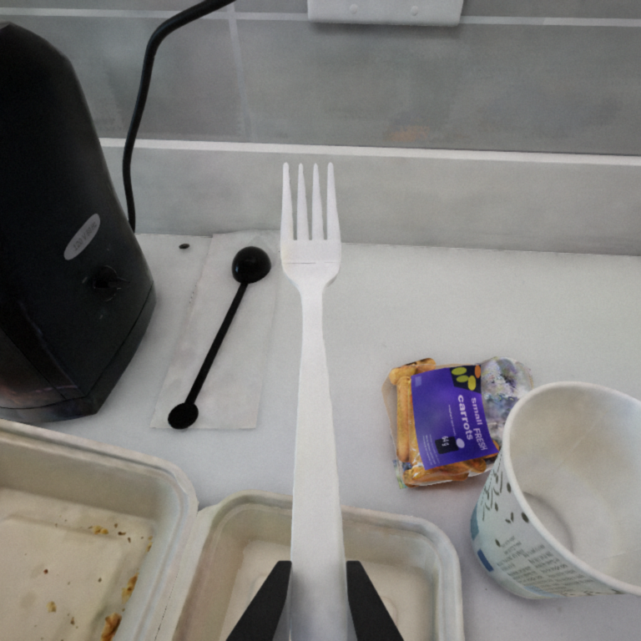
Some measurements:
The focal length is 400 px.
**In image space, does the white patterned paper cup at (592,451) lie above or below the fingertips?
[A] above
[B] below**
A

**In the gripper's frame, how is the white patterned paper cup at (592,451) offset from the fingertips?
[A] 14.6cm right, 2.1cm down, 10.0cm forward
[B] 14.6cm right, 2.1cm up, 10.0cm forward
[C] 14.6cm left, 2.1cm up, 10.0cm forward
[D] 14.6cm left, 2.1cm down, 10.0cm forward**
A

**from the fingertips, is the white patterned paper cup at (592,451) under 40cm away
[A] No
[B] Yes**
B

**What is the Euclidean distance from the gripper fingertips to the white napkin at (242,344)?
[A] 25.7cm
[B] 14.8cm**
A

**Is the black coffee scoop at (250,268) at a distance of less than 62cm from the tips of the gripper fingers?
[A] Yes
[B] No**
A

